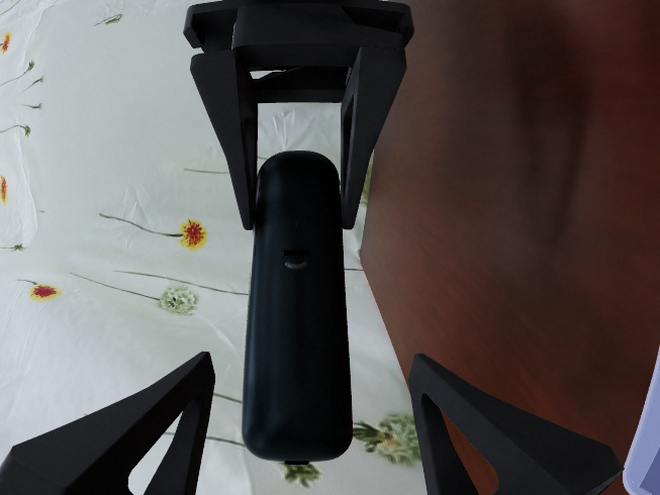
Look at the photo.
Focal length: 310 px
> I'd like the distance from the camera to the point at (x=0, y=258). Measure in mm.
417 millimeters
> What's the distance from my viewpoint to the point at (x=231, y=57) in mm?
100 millimeters
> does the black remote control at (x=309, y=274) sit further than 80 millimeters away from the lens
yes
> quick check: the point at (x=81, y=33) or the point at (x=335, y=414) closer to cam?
the point at (x=335, y=414)
